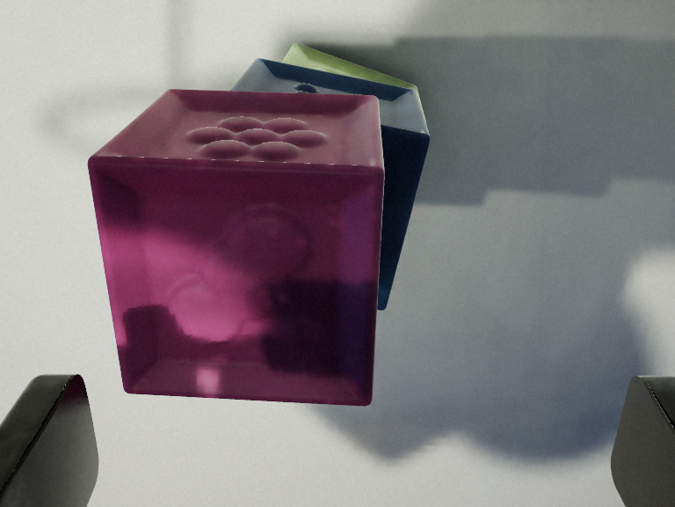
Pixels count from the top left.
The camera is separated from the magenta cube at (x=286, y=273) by 4.9 inches.
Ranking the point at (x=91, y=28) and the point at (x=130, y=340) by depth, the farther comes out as the point at (x=91, y=28).
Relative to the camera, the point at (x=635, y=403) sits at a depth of 3.9 inches.
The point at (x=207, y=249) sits 4.9 inches from the camera.
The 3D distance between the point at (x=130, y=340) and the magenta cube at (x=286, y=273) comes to 1.4 inches.
